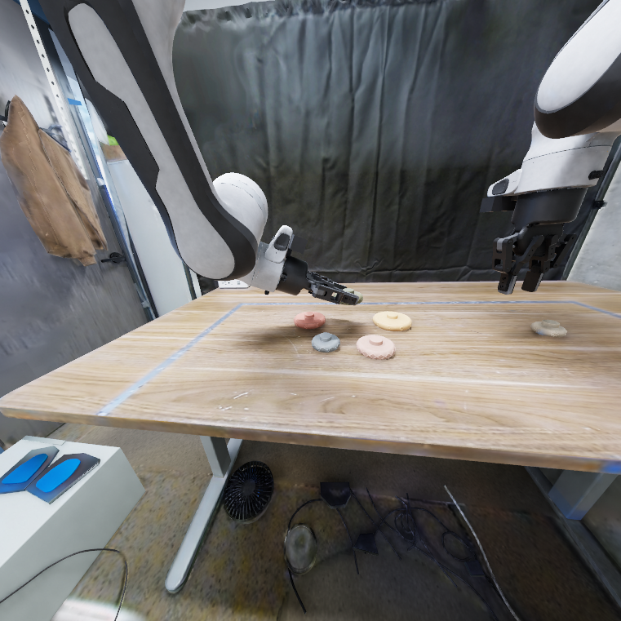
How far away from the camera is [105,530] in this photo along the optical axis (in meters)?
0.797

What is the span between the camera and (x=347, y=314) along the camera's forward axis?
592 mm

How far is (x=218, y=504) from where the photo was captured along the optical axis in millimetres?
900

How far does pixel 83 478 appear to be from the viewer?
740mm

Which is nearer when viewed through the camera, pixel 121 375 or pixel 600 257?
pixel 121 375

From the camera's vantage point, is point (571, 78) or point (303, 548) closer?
point (571, 78)

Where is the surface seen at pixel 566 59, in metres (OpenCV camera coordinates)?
(0.261, -0.256, 0.201)

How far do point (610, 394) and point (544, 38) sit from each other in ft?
3.212

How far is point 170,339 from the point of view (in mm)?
505

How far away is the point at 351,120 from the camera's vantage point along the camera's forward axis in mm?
676

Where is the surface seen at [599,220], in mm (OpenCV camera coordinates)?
(1051, -329, 724)

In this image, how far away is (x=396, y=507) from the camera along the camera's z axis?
2.822ft

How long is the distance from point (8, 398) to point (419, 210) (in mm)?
1140

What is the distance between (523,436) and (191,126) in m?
1.149

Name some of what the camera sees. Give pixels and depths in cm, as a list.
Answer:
- red ring [301, 318]: 53.7 cm
- yellow orange ring [393, 324]: 48.2 cm
- small cream ring [544, 325]: 43.9 cm
- blue grey ring [323, 342]: 42.2 cm
- pink ring [377, 346]: 39.9 cm
- floor fan [252, 490]: 86.8 cm

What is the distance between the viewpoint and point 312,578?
2.297 ft

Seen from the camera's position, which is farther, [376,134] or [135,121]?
[376,134]

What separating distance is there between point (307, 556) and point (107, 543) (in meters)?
0.790
